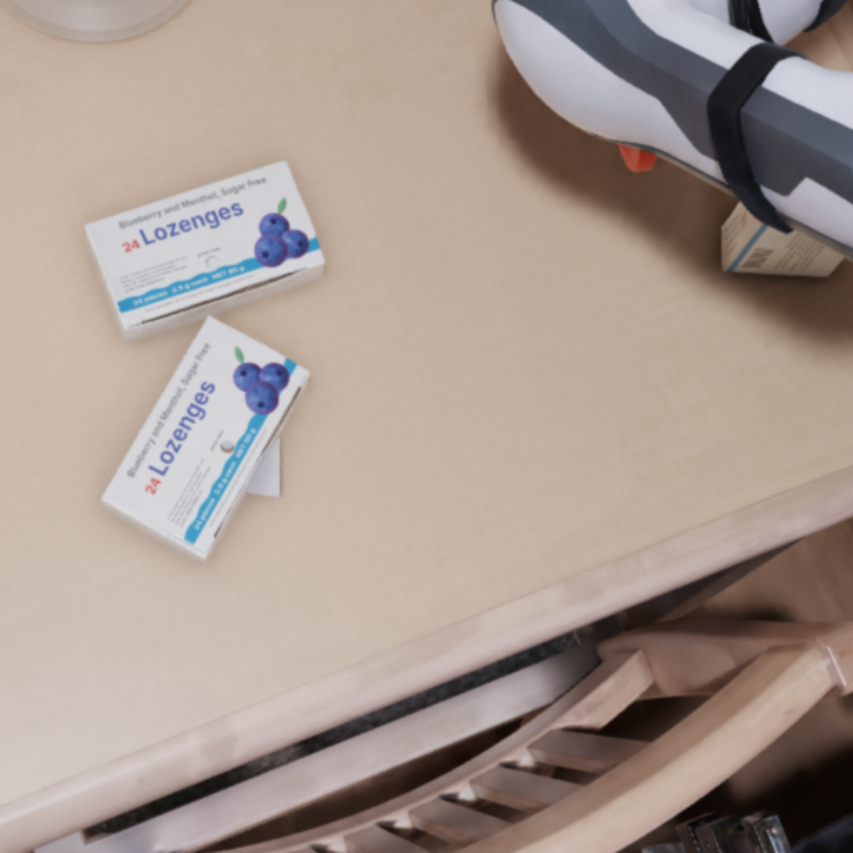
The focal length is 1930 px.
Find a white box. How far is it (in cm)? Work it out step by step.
Location: (212, 219)
Edges: (102, 285), (308, 216)
Span in pixels = √((308 - 102)² + (285 - 216)²) = 217 px
Real span ≈ 12.1 cm
Depth = focal length · real span / span in pixels = 1930 · 12.1 / 217 = 107.6 cm
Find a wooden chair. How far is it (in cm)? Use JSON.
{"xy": [561, 724], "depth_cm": 128.8}
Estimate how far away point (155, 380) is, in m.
1.083
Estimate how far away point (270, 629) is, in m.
1.063
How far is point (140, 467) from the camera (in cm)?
104.2
